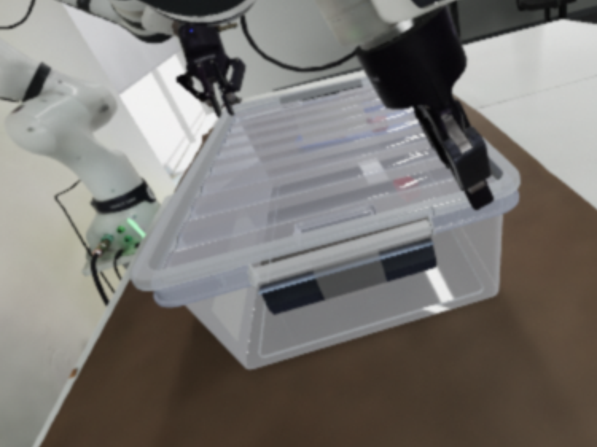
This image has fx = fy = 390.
**Question:** What distance is there between the clear box lid at 308,164 and the spot at pixel 438,75?
Options: 55.6 cm | 31.0 cm
**Answer:** 31.0 cm

**Question:** What distance is there between the spot at pixel 569,334 and the spot at pixel 34,423?
Options: 140.5 cm | 21.6 cm | 75.2 cm | 40.3 cm
**Answer:** 140.5 cm

**Question:** What distance is there between the spot at pixel 585,258 and the spot at pixel 15,365?
Options: 71.2 cm | 144.3 cm
**Answer:** 144.3 cm

**Question:** What distance is there between the spot at pixel 174,409 and the spot at pixel 179,328?
Options: 14.6 cm | 21.5 cm
**Answer:** 14.6 cm

**Question:** distance camera the spot at pixel 174,409
Options: 53.1 cm | 106.5 cm
**Answer:** 53.1 cm

**Question:** Find the depth of the clear box lid at 308,164.
Options: 119.2 cm | 55.9 cm
**Answer:** 55.9 cm

**Question:** Depth reading at the spot at pixel 34,423?
Options: 131.5 cm | 212.5 cm | 343.5 cm
**Answer:** 131.5 cm

